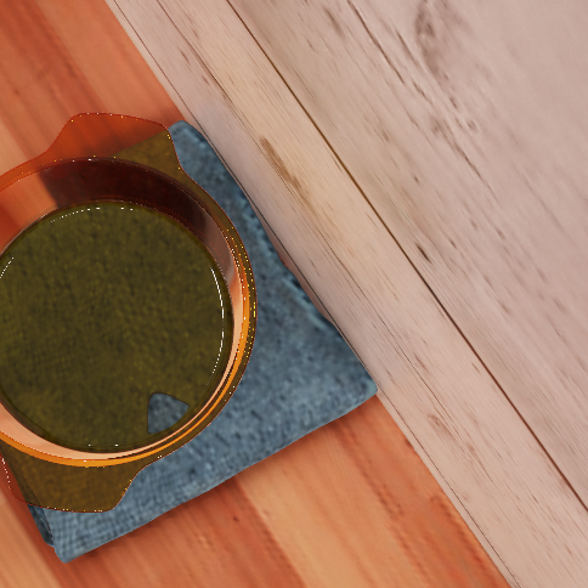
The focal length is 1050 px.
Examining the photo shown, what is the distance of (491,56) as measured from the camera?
0.397 feet

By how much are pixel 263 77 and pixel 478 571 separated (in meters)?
0.169

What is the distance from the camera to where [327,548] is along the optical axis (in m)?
0.307

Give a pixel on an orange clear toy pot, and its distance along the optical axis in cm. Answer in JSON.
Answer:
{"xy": [67, 317], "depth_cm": 30.1}

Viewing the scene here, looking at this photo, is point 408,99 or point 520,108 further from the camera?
point 408,99

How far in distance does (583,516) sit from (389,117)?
3.46 inches

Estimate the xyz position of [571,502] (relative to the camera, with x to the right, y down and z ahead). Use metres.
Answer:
(0.053, 0.040, 0.200)

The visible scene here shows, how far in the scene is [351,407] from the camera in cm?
30.5

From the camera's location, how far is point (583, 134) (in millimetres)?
113

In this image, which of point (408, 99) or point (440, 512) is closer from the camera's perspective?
point (408, 99)

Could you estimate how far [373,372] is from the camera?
0.298 metres

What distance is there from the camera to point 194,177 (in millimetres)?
311

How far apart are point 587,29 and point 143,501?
8.76 inches

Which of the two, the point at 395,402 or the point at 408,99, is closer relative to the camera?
the point at 408,99

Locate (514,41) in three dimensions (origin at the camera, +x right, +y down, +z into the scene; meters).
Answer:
(0.024, -0.027, 0.114)

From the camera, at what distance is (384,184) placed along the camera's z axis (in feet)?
0.606

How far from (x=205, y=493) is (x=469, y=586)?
8.2 cm

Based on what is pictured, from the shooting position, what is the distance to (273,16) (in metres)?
0.184
